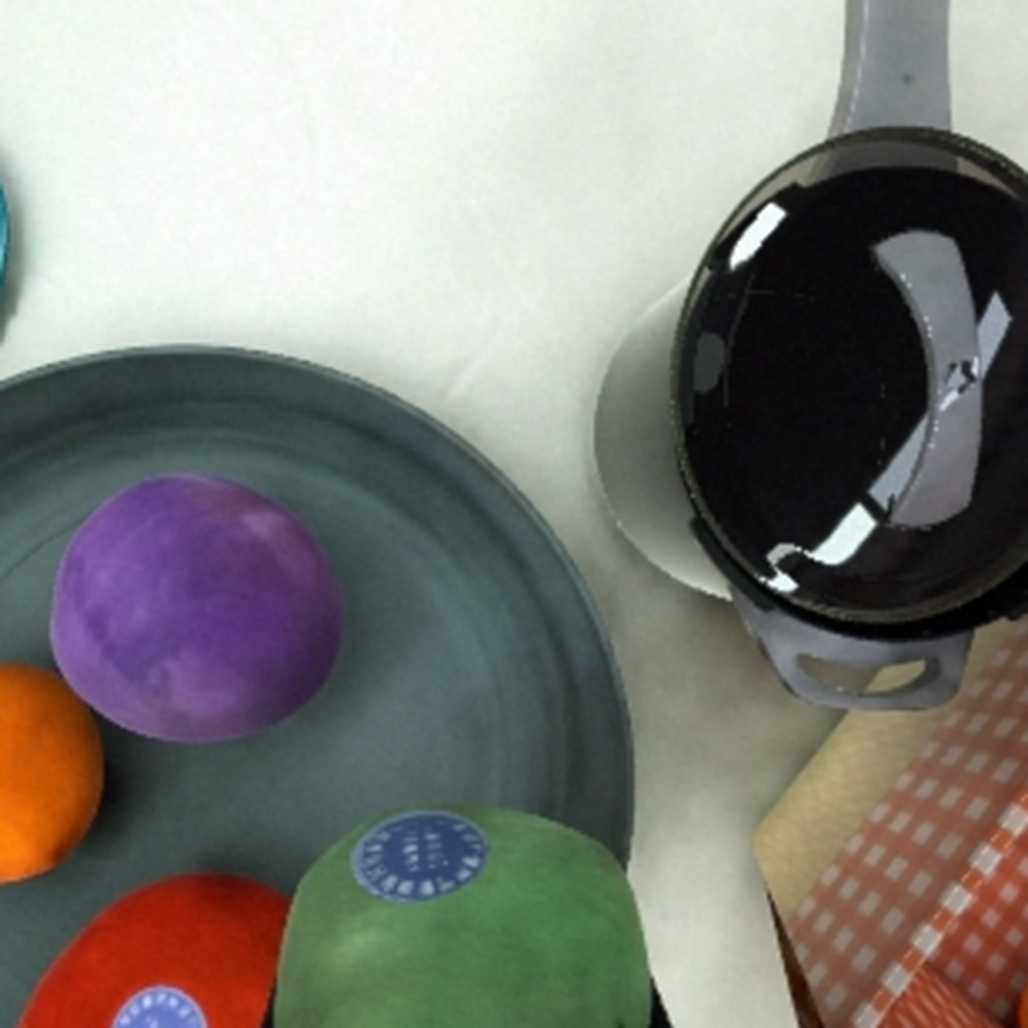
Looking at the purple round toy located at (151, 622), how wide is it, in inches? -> 2.6 inches
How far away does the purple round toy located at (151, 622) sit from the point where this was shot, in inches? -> 6.3 inches
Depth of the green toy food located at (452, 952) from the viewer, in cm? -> 10.1 centimeters
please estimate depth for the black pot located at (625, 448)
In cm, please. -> 21.5 centimeters
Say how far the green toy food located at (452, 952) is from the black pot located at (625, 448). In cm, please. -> 14.5 centimeters
